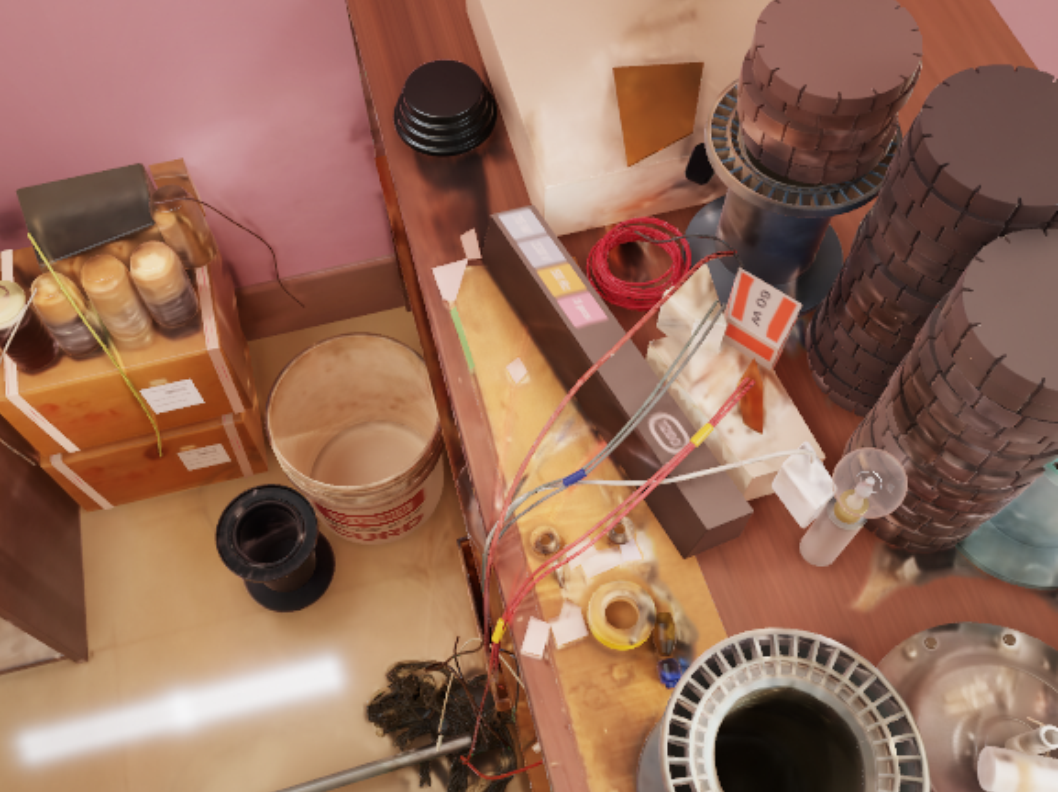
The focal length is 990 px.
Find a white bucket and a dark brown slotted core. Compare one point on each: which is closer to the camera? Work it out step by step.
White bucket: pixel (376, 426), depth ~ 181.5 cm
Dark brown slotted core: pixel (842, 41), depth ~ 76.5 cm
Depths: 76.5 < 181.5
Answer: dark brown slotted core
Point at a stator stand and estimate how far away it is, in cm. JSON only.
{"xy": [752, 780], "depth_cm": 76.3}
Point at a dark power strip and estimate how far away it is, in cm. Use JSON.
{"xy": [527, 266], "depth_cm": 93.5}
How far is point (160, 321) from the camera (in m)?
1.45
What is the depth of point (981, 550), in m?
0.84
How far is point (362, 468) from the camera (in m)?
1.78
